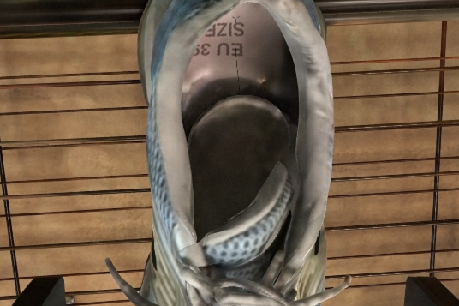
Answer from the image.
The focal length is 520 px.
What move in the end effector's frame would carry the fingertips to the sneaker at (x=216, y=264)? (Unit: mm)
left 4mm, then down 11mm, then forward 45mm
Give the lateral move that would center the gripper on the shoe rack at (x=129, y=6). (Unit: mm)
left 47mm
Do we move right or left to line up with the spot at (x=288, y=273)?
right
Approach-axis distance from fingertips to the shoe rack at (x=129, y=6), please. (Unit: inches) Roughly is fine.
6in
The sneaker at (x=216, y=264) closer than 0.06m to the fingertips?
yes
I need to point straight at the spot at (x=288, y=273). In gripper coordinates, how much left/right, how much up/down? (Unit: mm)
right 23mm, then down 16mm
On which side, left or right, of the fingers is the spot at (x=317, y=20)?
right
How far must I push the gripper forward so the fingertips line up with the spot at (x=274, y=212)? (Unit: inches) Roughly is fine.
2in
